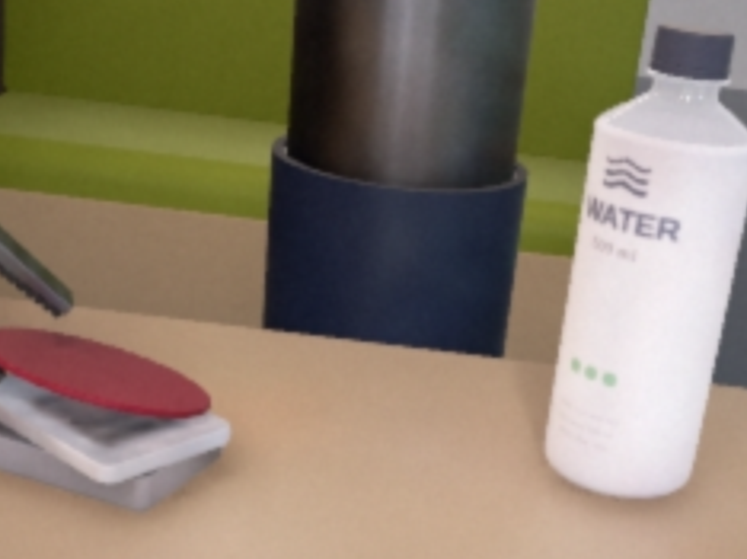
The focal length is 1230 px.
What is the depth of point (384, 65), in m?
0.757
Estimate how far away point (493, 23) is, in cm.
76.5
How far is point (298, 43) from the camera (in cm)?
79.5
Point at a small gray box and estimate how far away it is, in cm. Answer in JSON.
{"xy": [27, 458], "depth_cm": 47.7}
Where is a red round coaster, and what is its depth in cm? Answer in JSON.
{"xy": [167, 397], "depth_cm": 48.9}
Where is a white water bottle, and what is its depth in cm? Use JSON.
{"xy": [678, 276], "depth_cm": 48.5}
